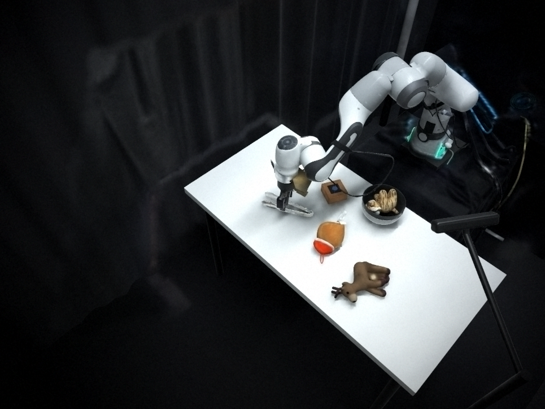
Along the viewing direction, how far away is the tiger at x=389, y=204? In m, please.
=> 1.68 m.
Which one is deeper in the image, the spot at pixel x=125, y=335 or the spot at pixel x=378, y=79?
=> The spot at pixel x=125, y=335.
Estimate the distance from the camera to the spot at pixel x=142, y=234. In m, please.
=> 2.13 m.
